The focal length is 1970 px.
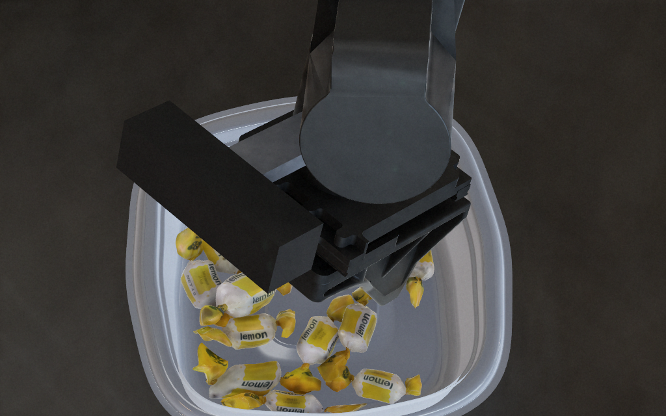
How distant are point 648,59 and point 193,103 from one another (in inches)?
9.40

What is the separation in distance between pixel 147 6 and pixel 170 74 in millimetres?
45

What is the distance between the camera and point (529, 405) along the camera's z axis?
945 millimetres

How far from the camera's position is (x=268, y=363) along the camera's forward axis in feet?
3.105

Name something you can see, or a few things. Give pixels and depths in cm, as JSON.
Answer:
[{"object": "sweet", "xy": [360, 324], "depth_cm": 94.7}]

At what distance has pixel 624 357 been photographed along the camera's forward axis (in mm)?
956

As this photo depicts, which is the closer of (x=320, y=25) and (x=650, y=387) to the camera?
(x=320, y=25)

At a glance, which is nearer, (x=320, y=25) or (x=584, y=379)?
(x=320, y=25)

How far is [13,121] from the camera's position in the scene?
101.9 centimetres

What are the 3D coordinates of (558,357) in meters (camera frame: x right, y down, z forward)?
(0.109, 0.073, 0.956)

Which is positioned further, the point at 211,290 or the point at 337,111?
the point at 211,290

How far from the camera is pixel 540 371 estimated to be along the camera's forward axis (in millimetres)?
953

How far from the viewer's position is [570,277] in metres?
0.976

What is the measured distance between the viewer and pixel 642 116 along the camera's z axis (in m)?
1.017

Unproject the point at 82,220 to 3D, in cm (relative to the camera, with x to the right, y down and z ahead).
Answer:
(-12.6, 0.6, 99.3)

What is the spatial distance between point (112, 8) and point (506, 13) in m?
0.210

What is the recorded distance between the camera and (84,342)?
0.962 m

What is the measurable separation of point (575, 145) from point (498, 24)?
82 millimetres
